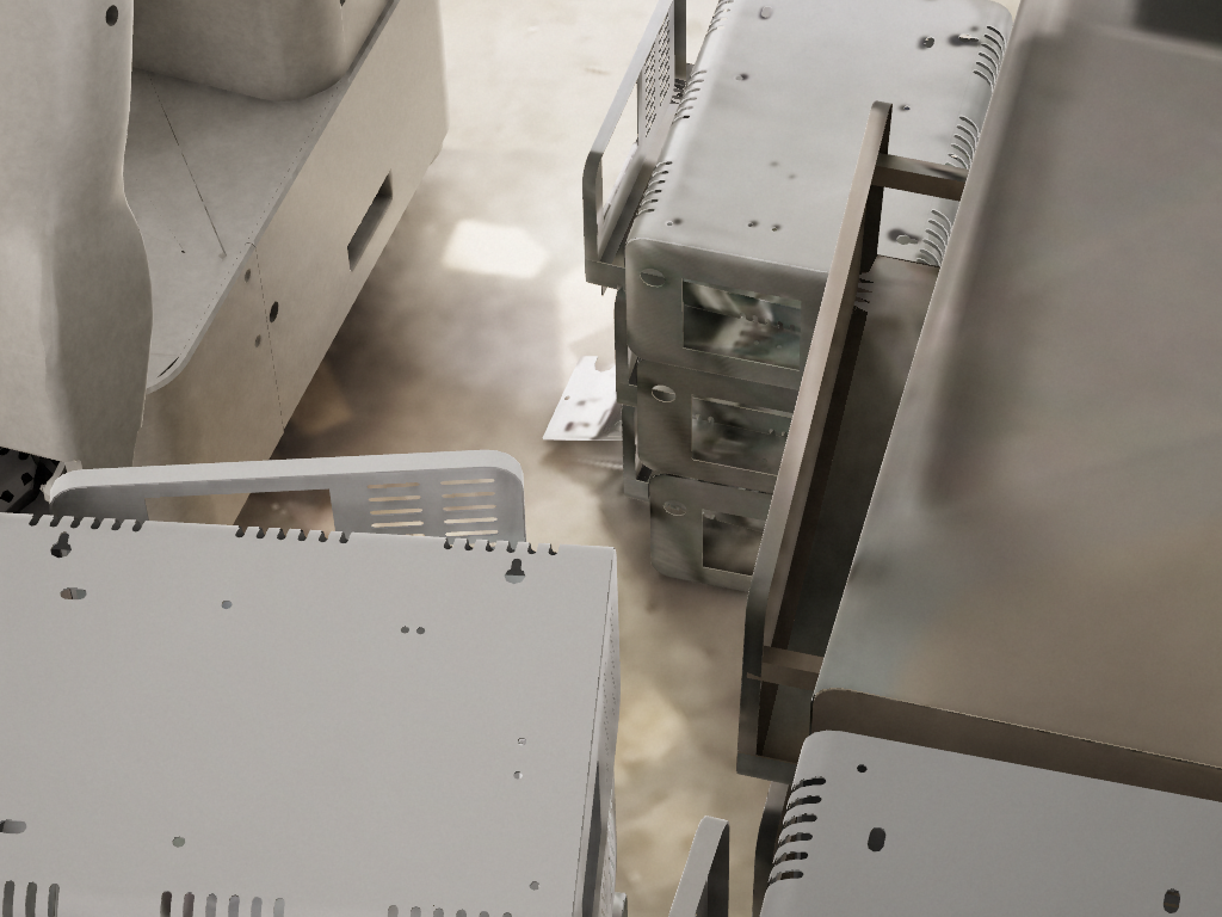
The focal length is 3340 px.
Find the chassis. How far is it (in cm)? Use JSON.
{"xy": [88, 491], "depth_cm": 134.1}
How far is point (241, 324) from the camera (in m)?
2.15
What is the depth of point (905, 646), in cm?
134.7
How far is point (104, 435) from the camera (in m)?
1.71
